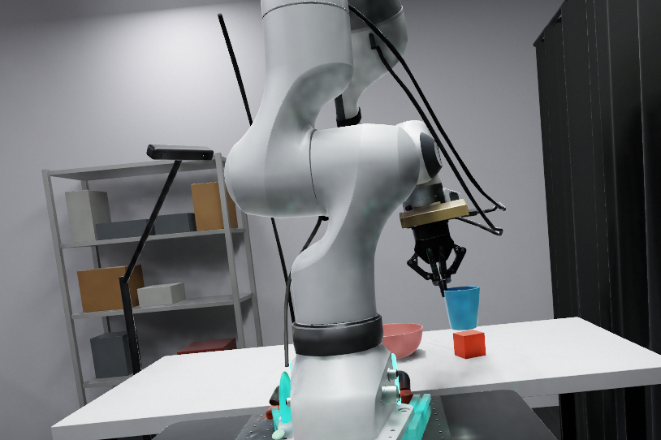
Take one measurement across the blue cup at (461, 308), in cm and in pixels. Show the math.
Real size ≈ 6.9 cm
Opposite edges: (445, 308), (479, 308)
Size in the image = 479 − 445 = 34 px
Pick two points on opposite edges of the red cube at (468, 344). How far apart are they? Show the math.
Real size ≈ 7.4 cm
Opposite edges: (453, 345), (485, 343)
Size in the image = √((485 − 453)² + (345 − 343)²) = 32 px
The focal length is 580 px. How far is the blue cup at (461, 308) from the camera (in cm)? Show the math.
Distance from the camera = focal length × real size / size in the image = 580 × 6.9 / 34 = 117.7 cm
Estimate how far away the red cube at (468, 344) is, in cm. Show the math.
Distance from the camera = focal length × real size / size in the image = 580 × 7.4 / 32 = 134.1 cm
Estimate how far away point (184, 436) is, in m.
0.915
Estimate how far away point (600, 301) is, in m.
2.108
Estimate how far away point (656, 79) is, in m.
1.499
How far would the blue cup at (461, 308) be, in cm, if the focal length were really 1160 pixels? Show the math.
Distance from the camera = focal length × real size / size in the image = 1160 × 6.9 / 34 = 235.4 cm
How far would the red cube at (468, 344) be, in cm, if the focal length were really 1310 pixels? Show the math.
Distance from the camera = focal length × real size / size in the image = 1310 × 7.4 / 32 = 302.9 cm
